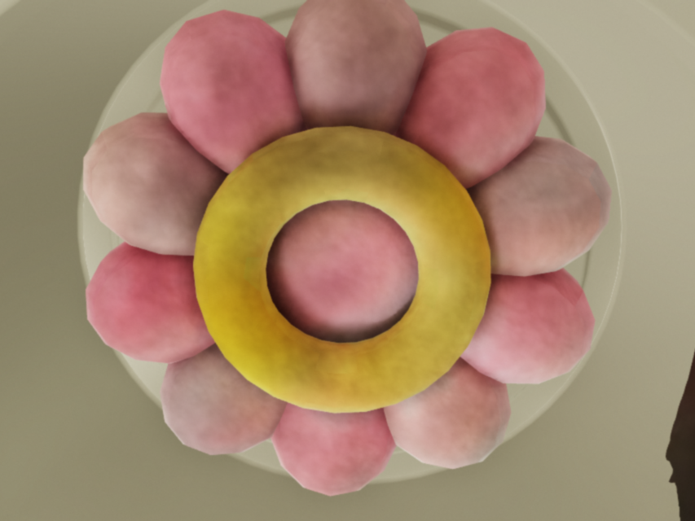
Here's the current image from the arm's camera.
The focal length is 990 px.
> Guess how far the point at <450, 336> is from the lens. Measure in cm.
12.0 centimeters
> The point at <166, 129>: more than 29 centimeters from the lens or not?
no
> How far is the point at <255, 308> away from the pink flower toy at <428, 234>? Measure in cm.
2.3 centimeters
> Distance of the pink flower toy at <428, 234> from the lens? Measure in cm.
11.7 centimeters
> What depth would a depth sensor at the camera report for the point at <446, 318>? Measure in cm.
11.9 centimeters
> Distance of the point at <489, 426> from the lens? Measure in cm.
13.1 centimeters
> is the point at <107, 168> closer than 9 centimeters to the camera
no
> Checking: how far is the point at <520, 66> from my camera right now? Measure in cm.
11.8 centimeters
